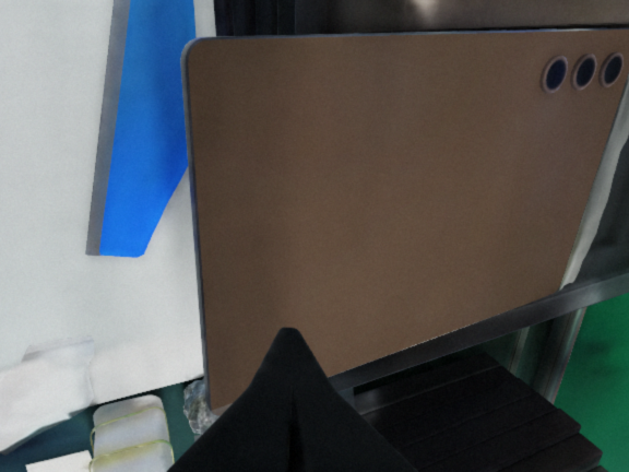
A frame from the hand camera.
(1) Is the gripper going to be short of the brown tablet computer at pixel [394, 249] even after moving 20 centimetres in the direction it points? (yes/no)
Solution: No
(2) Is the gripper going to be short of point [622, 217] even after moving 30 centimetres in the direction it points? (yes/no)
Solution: No
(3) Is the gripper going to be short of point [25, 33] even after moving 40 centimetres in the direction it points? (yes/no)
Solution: No
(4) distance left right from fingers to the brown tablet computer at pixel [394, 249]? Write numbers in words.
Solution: Six centimetres right
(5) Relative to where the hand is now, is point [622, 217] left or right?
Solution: Right
